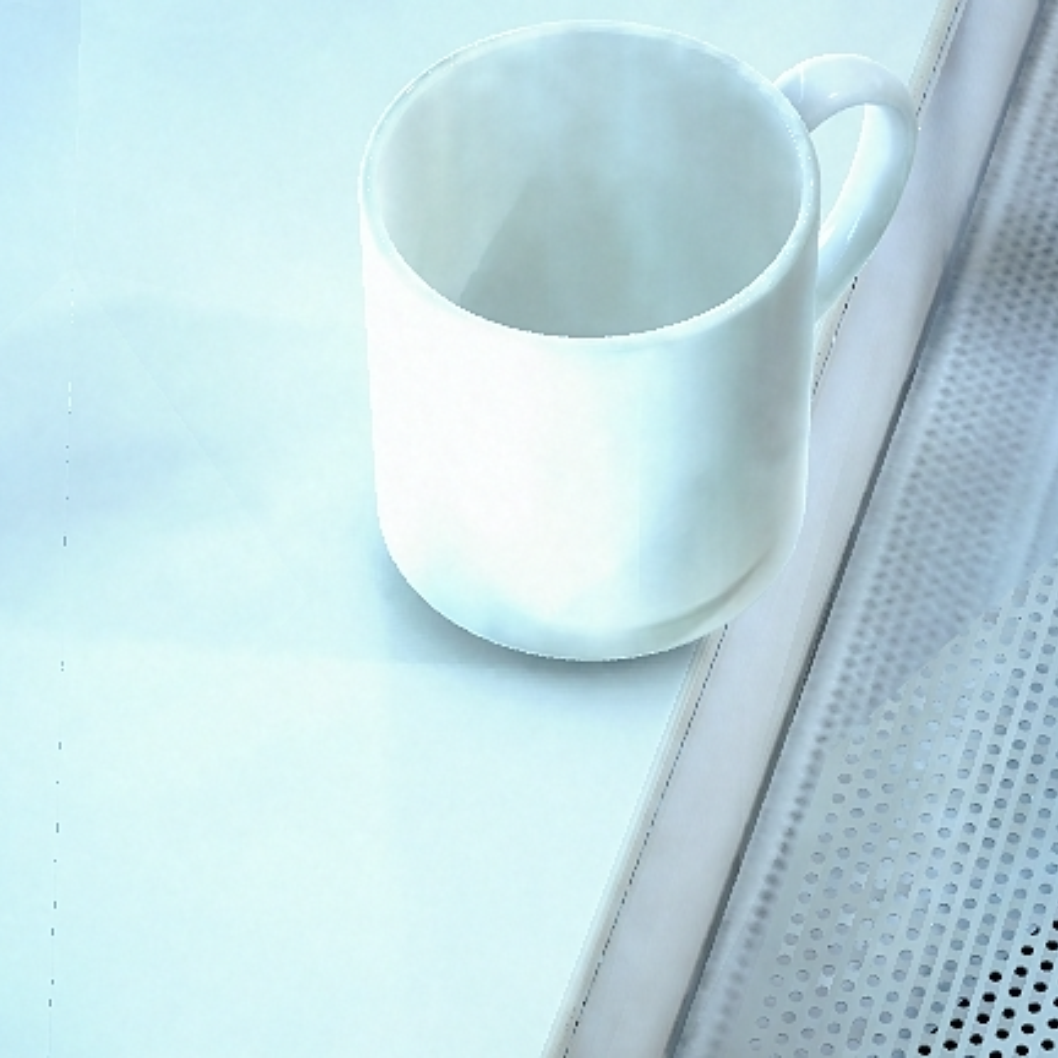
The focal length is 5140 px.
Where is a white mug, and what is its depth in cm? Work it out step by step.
Position in the image: (584, 446)
Edge pixels: (566, 658), (657, 27)
Span in pixels = √((657 - 566)² + (658 - 27)²) = 638 px
Physical span ≈ 13.0 cm
Depth = focal length · physical span / span in pixels = 5140 · 13.0 / 638 = 104.7 cm
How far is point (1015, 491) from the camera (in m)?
1.32
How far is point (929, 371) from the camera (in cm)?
134.8
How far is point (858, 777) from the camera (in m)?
1.26
